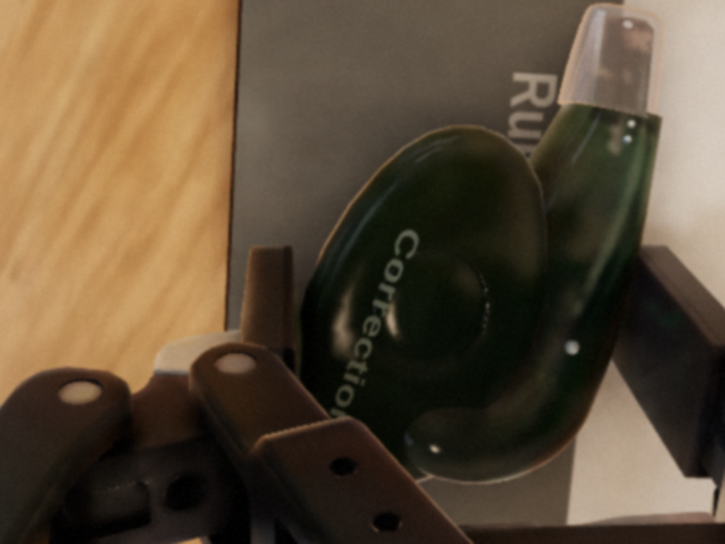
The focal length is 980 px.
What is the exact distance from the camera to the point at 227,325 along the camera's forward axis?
0.644 ft

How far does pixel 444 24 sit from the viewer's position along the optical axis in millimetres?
183

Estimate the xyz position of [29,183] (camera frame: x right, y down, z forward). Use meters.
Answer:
(-0.066, -0.018, 0.190)

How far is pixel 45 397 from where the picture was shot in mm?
111

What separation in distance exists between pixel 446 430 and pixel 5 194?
9.9 centimetres

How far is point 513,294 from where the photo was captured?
0.155m

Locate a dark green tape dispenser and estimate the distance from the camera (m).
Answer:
(522, 273), 0.155 m

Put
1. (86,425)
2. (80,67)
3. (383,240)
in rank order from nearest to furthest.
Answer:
(86,425) < (383,240) < (80,67)

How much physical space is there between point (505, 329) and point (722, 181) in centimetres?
6.5

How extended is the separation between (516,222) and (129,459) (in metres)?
0.072

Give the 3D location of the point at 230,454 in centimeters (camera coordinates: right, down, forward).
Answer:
(-1.4, 2.0, 10.6)

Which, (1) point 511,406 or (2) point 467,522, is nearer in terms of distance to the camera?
(1) point 511,406

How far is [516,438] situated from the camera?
0.518ft

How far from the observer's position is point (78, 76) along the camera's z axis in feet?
0.616

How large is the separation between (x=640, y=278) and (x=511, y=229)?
2.3cm

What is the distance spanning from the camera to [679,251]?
0.194 metres

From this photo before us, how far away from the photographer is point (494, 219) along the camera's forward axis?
0.502ft

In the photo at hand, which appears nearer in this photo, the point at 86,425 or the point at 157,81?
the point at 86,425
